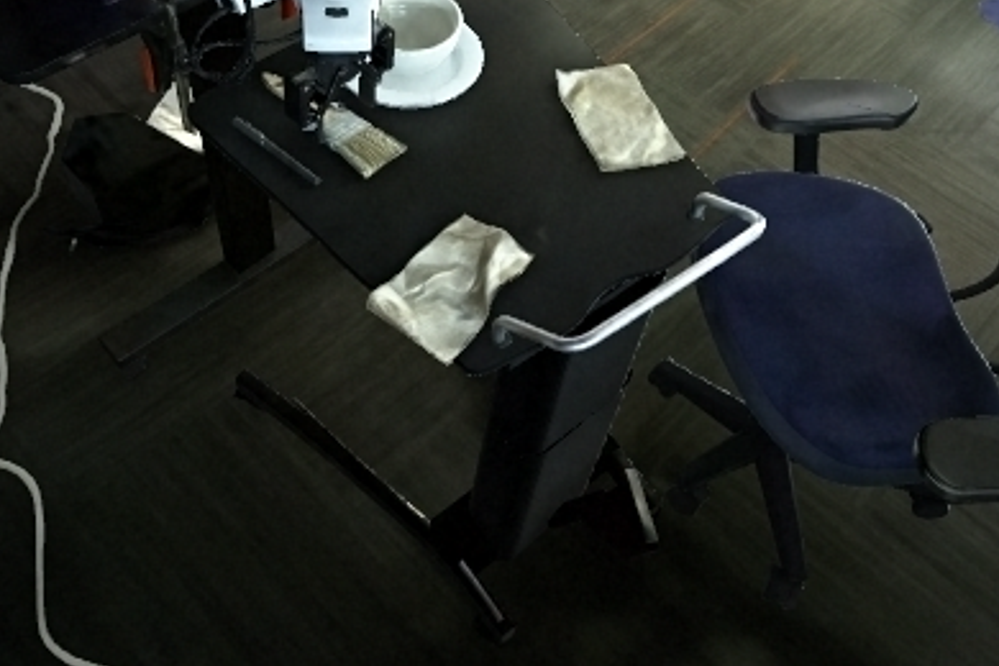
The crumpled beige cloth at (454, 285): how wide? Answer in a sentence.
The span of the crumpled beige cloth at (454, 285) from edge to edge is 0.10 m.
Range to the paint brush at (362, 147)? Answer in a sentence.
The depth of the paint brush at (362, 147) is 1.13 m.
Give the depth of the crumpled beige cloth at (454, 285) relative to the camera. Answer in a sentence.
The range from the camera to the crumpled beige cloth at (454, 285) is 1.03 m.
